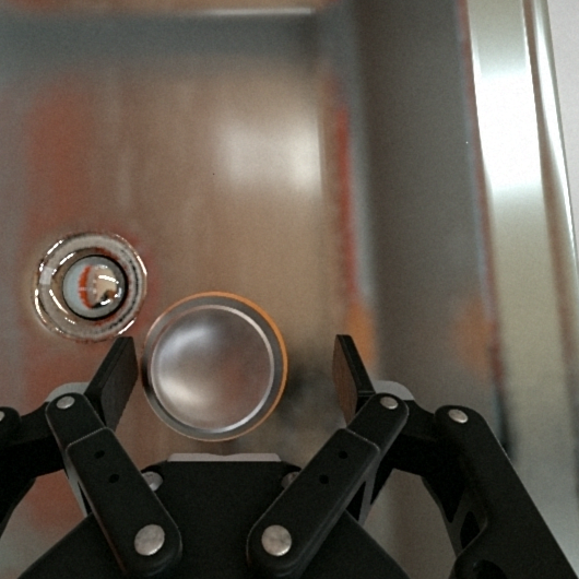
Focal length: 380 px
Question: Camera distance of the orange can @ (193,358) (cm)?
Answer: Roughly 13.8 cm.

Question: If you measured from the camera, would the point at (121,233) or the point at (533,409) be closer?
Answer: The point at (533,409).

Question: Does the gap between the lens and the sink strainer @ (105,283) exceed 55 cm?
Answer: No.

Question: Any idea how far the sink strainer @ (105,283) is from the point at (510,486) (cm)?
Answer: Roughly 22.3 cm.

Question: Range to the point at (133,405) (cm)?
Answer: Roughly 22.3 cm.

